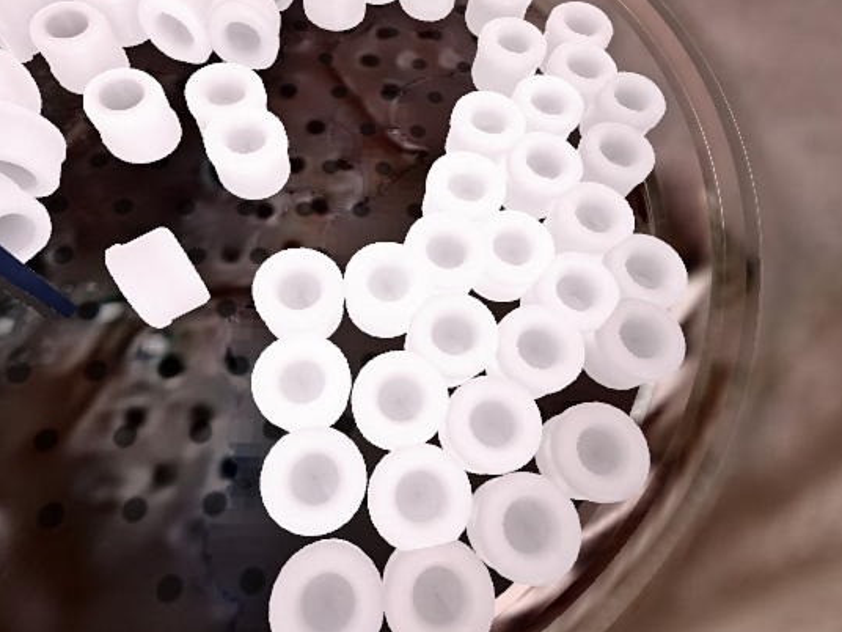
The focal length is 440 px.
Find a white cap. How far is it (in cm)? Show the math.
Location: (407, 478)
Opposite edges: (367, 504), (470, 487)
Size in pixels = sqrt((470 - 367)^2 + (504 - 487)^2) = 104 px
Actual size: about 2.4 cm
Depth = focal length * actual size / size in pixels = 440 * 2.4 / 104 = 10.2 cm
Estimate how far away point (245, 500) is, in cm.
11.1
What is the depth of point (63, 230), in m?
0.133
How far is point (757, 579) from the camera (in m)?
0.070
